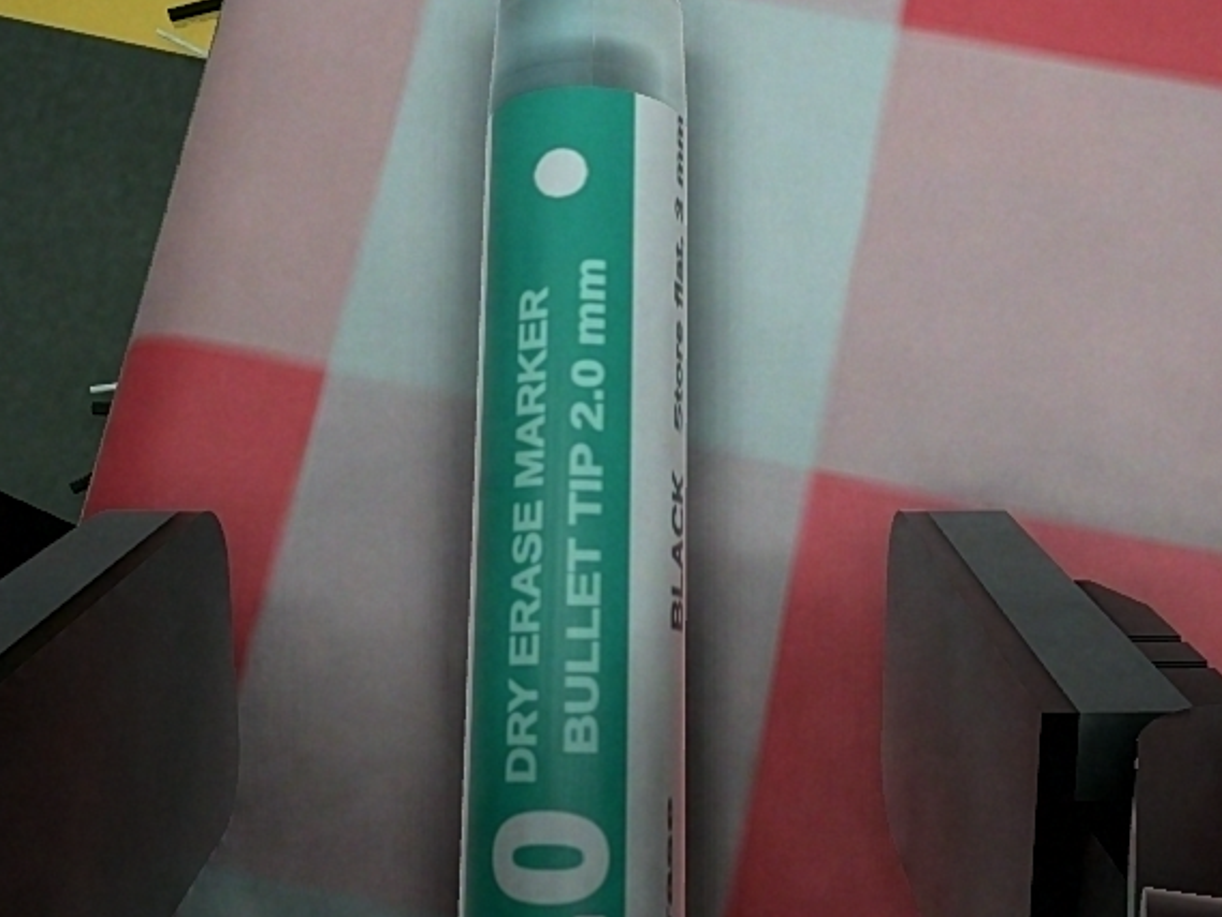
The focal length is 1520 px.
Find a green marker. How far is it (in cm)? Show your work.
Position in the image: (619, 108)
Edge pixels: (474, 457), (684, 458)
Apparent size = √((684 − 474)² + (458 − 457)²) = 210 px
Actual size ≈ 1.6 cm
Depth = focal length × actual size / apparent size = 1520 × 1.6 / 210 = 11.6 cm
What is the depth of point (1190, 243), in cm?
12.9
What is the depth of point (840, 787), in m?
0.12
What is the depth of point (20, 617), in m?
0.08
